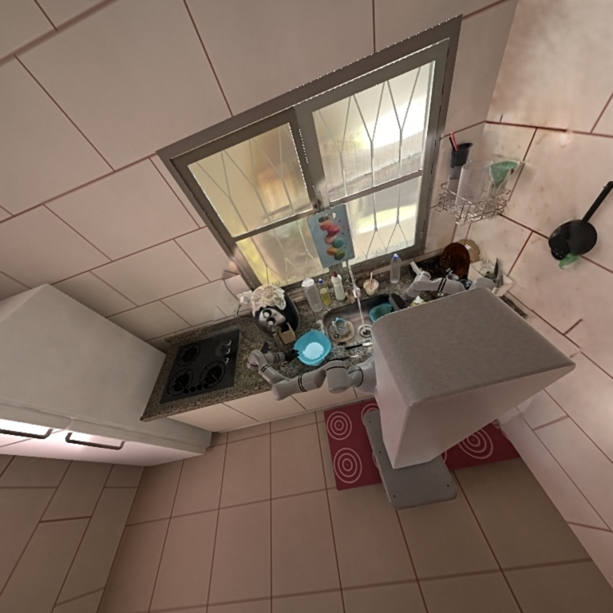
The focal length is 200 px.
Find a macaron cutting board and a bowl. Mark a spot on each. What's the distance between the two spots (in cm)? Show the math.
Macaron cutting board: pixel (337, 232), depth ~ 120.0 cm
Bowl: pixel (316, 340), depth ~ 131.8 cm
Difference across the image ~ 66.5 cm
Depth difference = 131.8 - 120.0 = 11.8 cm
Total distance = sqrt(difference across the image**2 + depth difference**2) = sqrt(66.5**2 + 11.8**2) = 67.5 cm
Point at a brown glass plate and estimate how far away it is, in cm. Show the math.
Position in the image: (460, 262)
Opposite edges: (445, 270), (466, 248)
Span in the image = sqrt((466 - 445)**2 + (270 - 248)**2) = 30 px
Actual span ~ 18.6 cm
Depth = focal length * actual span / span in the image = 200 * 18.6 / 30 = 124.0 cm
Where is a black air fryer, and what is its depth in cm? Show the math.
Position in the image: (273, 324)
Opposite edges: (261, 331), (297, 312)
Span in the image = sqrt((297 - 261)**2 + (331 - 312)**2) = 41 px
Actual span ~ 27.3 cm
Depth = focal length * actual span / span in the image = 200 * 27.3 / 41 = 133.2 cm
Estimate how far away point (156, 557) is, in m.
1.558
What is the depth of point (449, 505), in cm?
130.6
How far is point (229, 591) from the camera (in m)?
1.340
